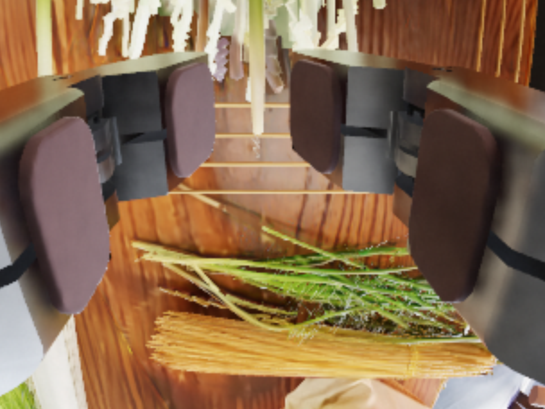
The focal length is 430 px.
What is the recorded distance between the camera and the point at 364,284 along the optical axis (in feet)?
0.820

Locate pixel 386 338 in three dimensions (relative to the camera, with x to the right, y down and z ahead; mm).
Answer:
(76, 88, 266)

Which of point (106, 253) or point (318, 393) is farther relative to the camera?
point (318, 393)

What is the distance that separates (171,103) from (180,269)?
16.3 cm

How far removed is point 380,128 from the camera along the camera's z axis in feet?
0.337

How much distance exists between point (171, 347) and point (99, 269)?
18.8cm

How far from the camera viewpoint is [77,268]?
62 millimetres

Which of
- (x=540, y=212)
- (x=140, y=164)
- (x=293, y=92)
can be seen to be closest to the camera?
(x=540, y=212)

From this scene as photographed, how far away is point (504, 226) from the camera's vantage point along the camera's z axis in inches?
2.08

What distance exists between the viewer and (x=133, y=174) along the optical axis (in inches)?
4.10

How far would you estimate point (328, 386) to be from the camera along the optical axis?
281 millimetres

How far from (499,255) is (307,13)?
0.147m

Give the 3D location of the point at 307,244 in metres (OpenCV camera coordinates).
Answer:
(0.020, 0.023, 0.238)

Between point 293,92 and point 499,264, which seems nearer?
point 499,264

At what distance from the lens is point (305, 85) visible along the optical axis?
11.8 cm

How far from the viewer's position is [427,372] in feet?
0.880
